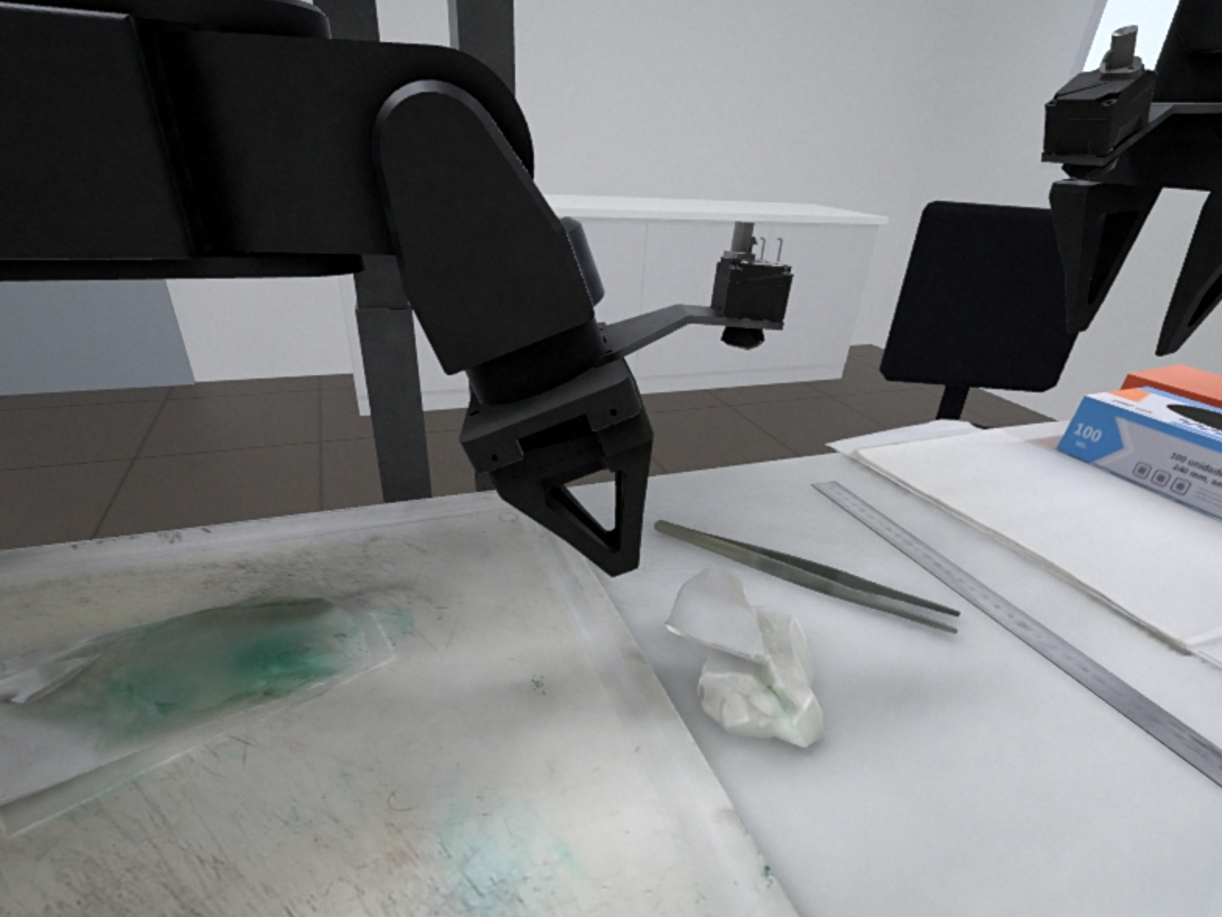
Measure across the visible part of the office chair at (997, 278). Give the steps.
Actual size ≈ 46.9 cm
Edges: (961, 413), (1018, 205)
Size in pixels = √((1018 - 961)² + (413 - 205)²) = 216 px
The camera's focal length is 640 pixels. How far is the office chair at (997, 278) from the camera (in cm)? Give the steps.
Distance from the camera = focal length × actual size / size in pixels = 640 × 46.9 / 216 = 139.0 cm
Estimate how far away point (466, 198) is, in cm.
19.9
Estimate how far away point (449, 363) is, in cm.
22.3
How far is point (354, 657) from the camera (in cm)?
32.8
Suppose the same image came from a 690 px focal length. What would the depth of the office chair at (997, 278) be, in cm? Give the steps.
Distance from the camera = focal length × actual size / size in pixels = 690 × 46.9 / 216 = 149.8 cm
